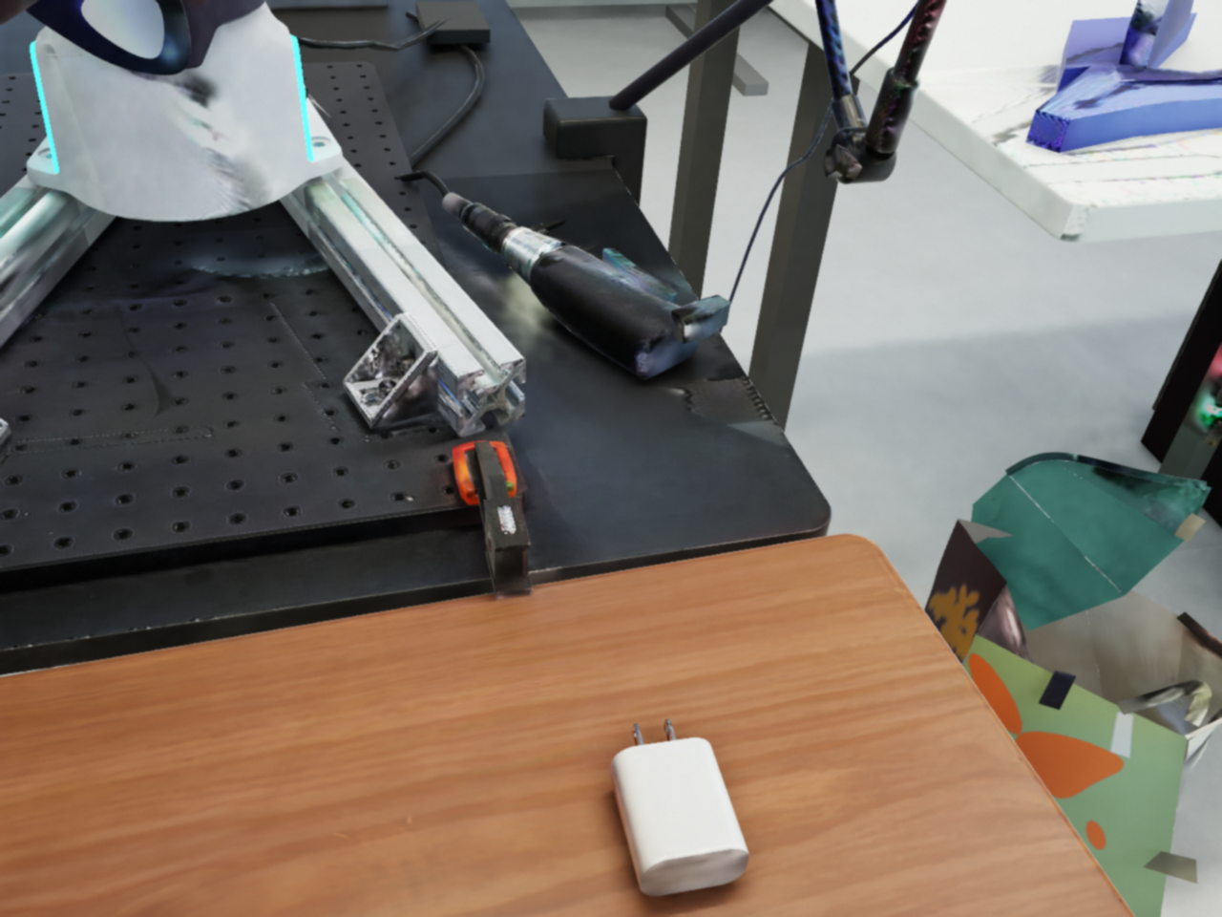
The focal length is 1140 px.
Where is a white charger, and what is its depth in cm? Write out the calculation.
Pixel: (681, 781)
Opposite edges: (660, 742), (699, 889)
Apparent size = √((699 − 660)² + (889 − 742)²) = 152 px
Actual size ≈ 5.2 cm
Distance = focal length × actual size ÷ apparent size = 1140 × 5.2 ÷ 152 = 39.0 cm
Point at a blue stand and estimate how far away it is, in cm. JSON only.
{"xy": [1094, 77], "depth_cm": 84.6}
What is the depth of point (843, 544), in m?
0.547
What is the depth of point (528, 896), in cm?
39.5
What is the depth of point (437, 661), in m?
0.473
